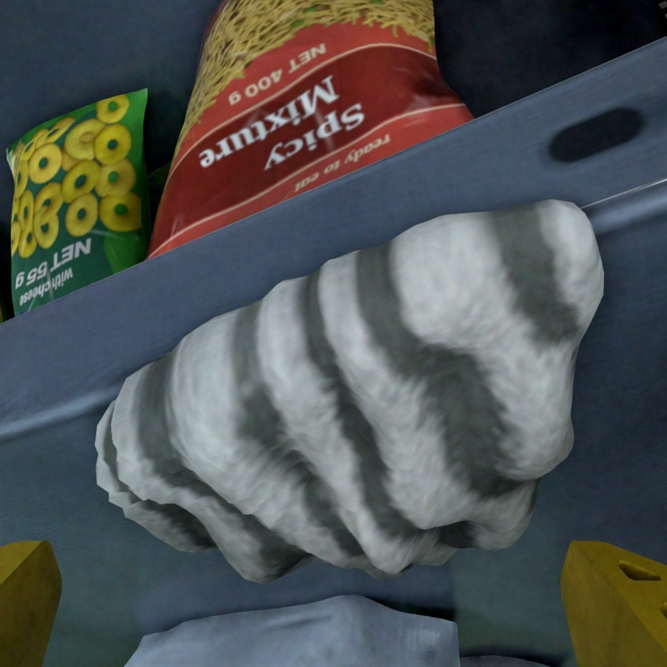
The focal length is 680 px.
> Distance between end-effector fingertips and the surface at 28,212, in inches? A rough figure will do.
around 18 inches
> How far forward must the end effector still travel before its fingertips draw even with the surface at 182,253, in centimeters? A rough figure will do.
around 4 centimeters
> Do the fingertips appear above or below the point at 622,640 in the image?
above
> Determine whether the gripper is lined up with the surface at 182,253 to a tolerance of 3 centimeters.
nope
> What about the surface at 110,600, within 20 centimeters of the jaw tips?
yep
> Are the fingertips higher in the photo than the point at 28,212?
nope
